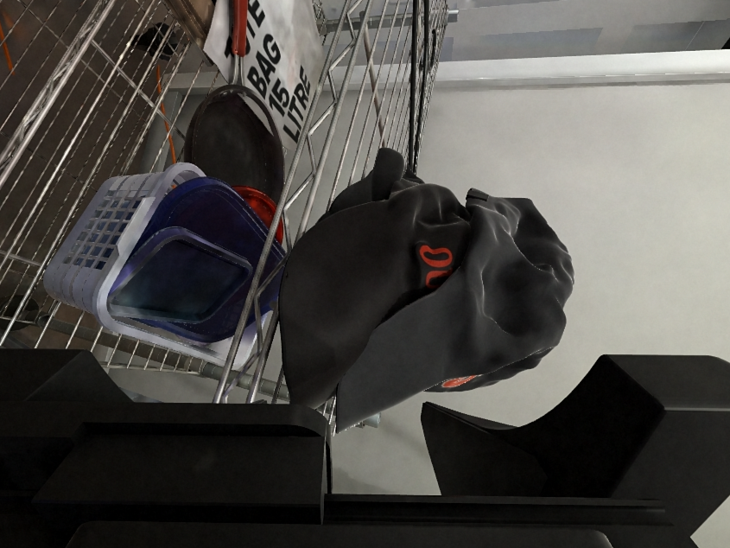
- Distance between the dark gray baseball cap located at <466, 321> and the small lid located at <188, 277> please
[centimetres]
- 30.6 centimetres
- Can you tell if the dark gray baseball cap located at <466, 321> is closer to the camera than pixel <276, 506>?
- no
- depth from camera for the small lid located at <188, 277>
[centimetres]
- 35.9 centimetres
- How far away from the viewer does the white basket located at <80, 289> sit (centimetres)?
- 28.4 centimetres
- Who's closer to the camera, pixel <684, 255> or pixel <464, 485>?
- pixel <464, 485>
- Which one's further back, pixel <356, 88> or pixel <417, 318>?
- pixel <356, 88>
- Pixel <575, 542> is how far from the camera (centimetres)?
- 3.0 centimetres
- Tell me how far into the scene pixel <724, 268> sits, measured from the camera. [centimetres]
- 74.6 centimetres
